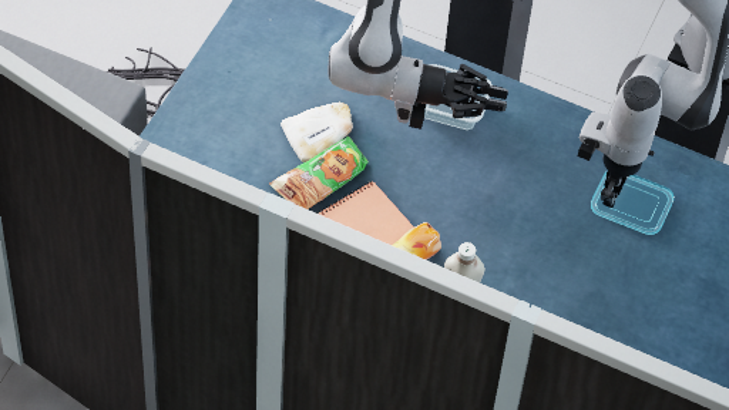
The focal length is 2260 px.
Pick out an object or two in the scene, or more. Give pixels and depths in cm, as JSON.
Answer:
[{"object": "white snack packet", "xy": [333, 118], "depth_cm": 452.0}]

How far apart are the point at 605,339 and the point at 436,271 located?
0.309 meters

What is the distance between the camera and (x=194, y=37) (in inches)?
218.69

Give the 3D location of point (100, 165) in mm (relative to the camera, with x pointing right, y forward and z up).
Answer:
(-478, 4089, 71)

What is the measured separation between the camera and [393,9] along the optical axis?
4187 millimetres

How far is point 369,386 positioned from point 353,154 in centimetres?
50.3

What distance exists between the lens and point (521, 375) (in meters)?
3.930

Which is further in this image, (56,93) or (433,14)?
(433,14)

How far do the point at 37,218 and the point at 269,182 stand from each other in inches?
18.11

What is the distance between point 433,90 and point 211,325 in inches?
24.36

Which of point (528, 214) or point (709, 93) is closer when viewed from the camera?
point (709, 93)

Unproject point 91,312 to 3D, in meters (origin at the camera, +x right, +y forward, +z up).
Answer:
(-0.552, 4.578, -0.218)

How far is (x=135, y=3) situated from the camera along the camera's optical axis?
560.7 cm

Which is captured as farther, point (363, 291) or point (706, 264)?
point (706, 264)

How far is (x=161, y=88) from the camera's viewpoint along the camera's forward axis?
5462 mm

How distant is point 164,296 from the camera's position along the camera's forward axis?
4.323 meters

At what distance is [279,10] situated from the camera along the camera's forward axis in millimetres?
4692

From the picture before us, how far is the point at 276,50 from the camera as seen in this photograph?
4632 millimetres
